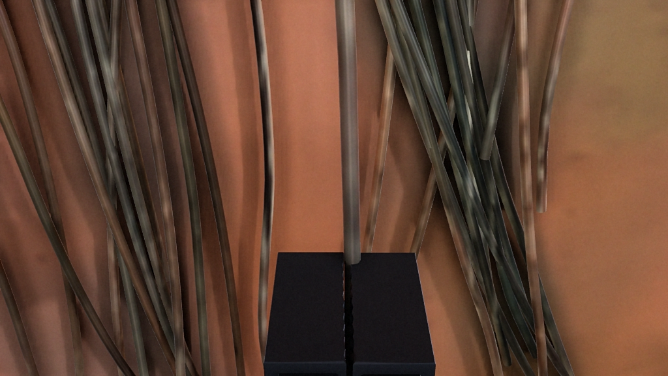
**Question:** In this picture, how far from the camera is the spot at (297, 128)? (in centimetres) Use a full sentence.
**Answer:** From where the picture was taken, the spot at (297, 128) is about 13.1 centimetres away.

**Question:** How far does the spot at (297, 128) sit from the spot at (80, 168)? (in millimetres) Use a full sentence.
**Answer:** From the spot at (80, 168) to the spot at (297, 128) it is 42 millimetres.

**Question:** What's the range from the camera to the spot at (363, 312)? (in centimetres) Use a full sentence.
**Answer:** The z-distance from the camera to the spot at (363, 312) is 7.4 centimetres.

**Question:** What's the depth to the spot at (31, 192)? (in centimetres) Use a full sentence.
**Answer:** Relative to the camera, the spot at (31, 192) sits at a depth of 13.0 centimetres.

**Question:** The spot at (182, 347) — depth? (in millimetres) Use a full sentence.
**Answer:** The distance from the camera to the spot at (182, 347) is 145 millimetres.

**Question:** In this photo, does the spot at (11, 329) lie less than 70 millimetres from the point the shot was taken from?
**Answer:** no

